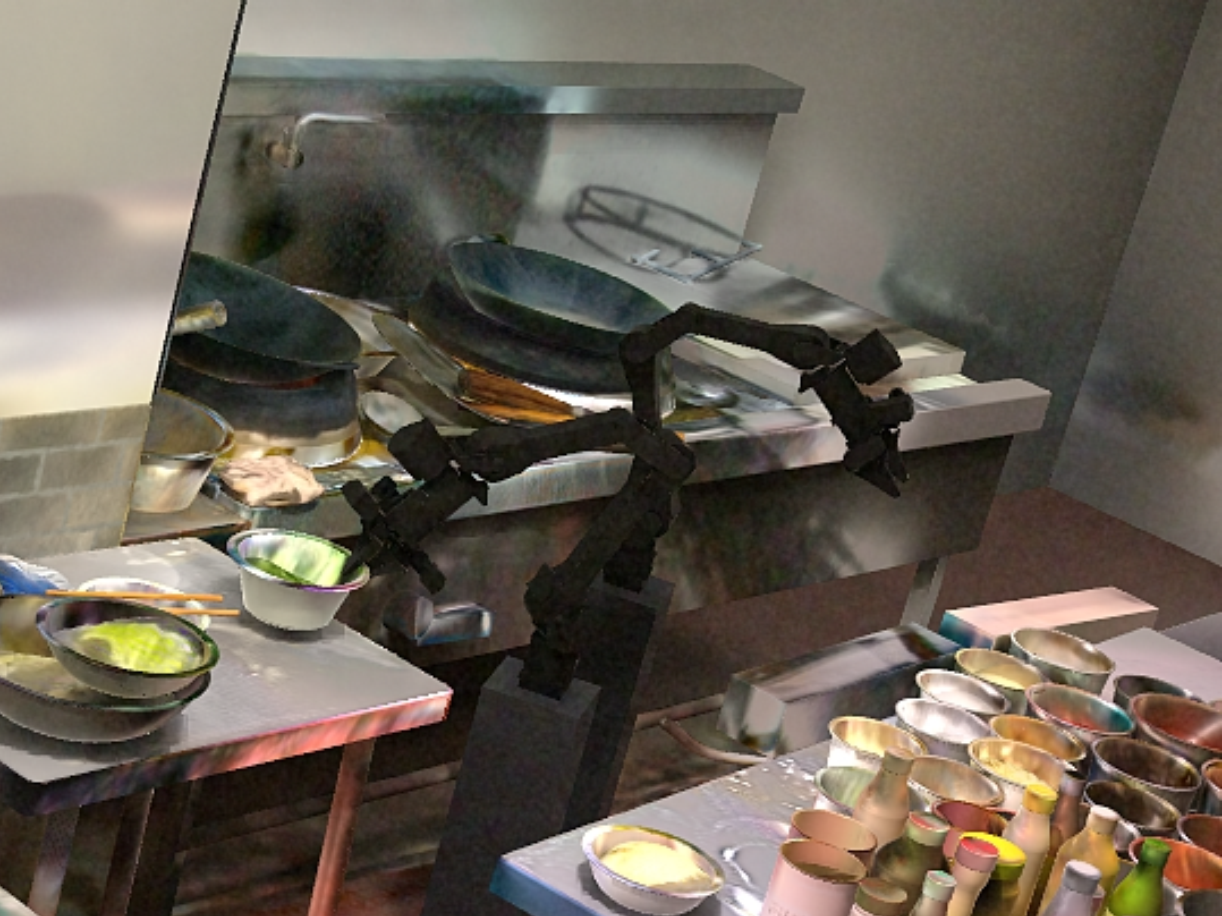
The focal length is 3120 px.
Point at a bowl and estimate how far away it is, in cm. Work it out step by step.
Location: (631, 833)
Edges: (583, 852), (718, 890)
Span in pixels = √((718 − 583)² + (890 − 852)²) = 140 px
Physical span ≈ 16.4 cm
Depth = focal length × physical span ÷ span in pixels = 3120 × 16.4 ÷ 140 = 365.5 cm
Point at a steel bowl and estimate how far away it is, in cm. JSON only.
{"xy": [311, 606], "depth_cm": 407.1}
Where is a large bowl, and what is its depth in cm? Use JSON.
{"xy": [10, 631], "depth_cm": 379.7}
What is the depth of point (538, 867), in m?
3.699
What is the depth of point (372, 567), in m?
4.144
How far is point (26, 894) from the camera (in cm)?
444.4
